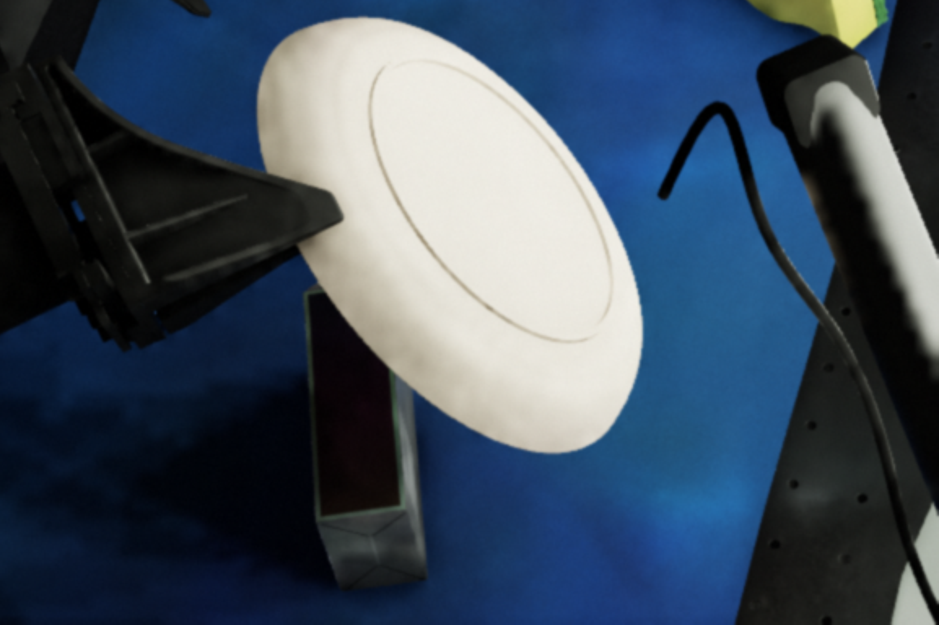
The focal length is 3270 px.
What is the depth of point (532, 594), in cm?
138.3
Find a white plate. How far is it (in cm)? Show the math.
Pixel: (500, 336)
Edge pixels: (303, 29), (605, 432)
Size in the image = sqrt((605 - 303)^2 + (432 - 29)^2) = 504 px
True size ≈ 19.3 cm
Distance = focal length * true size / size in the image = 3270 * 19.3 / 504 = 125.2 cm
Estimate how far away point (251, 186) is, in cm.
120.0
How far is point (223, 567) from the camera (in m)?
1.42
